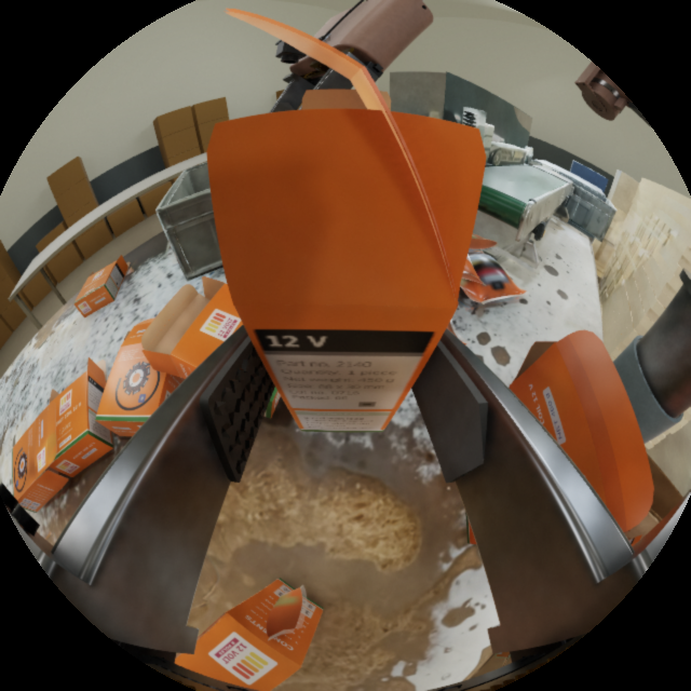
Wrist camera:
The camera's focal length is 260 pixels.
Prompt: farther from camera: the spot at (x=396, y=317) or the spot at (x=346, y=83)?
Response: the spot at (x=346, y=83)

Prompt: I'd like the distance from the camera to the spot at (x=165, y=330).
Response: approx. 243 millimeters

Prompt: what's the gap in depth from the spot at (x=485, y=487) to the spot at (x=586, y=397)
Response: approx. 44 millimeters

